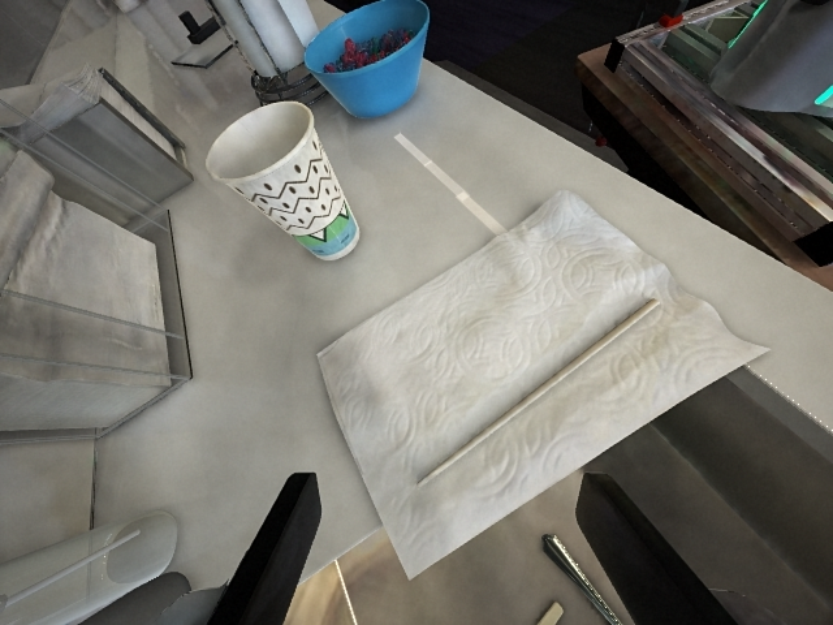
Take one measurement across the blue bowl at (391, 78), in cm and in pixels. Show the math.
Physical size ≈ 16.7 cm
Edge pixels: (333, 95), (426, 6)
Size in the image = √((426 - 333)² + (95 - 6)²) = 129 px
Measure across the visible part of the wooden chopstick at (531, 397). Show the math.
Physical size ≈ 22.2 cm
Edge pixels: (417, 486), (657, 299)
Size in the image = √((657 - 417)² + (486 - 299)²) = 304 px
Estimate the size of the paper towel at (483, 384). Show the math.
Physical size ≈ 28.4 cm
Edge pixels: (357, 465), (666, 268)
Size in the image = √((666 - 357)² + (465 - 268)²) = 366 px
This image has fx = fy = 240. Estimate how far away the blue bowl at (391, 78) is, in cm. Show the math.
Depth = focal length × physical size / size in the image = 240 × 16.7 / 129 = 31.1 cm
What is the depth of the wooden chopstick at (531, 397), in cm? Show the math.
Depth = focal length × physical size / size in the image = 240 × 22.2 / 304 = 17.5 cm
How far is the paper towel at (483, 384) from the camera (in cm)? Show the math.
Depth = focal length × physical size / size in the image = 240 × 28.4 / 366 = 18.6 cm
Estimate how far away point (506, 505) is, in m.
0.157
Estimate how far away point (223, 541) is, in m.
0.188
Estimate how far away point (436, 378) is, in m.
0.197
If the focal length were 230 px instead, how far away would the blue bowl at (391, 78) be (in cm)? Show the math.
Depth = focal length × physical size / size in the image = 230 × 16.7 / 129 = 29.8 cm
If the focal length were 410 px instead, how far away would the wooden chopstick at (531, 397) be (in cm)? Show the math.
Depth = focal length × physical size / size in the image = 410 × 22.2 / 304 = 29.9 cm
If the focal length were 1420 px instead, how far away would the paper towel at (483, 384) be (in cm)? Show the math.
Depth = focal length × physical size / size in the image = 1420 × 28.4 / 366 = 110.2 cm
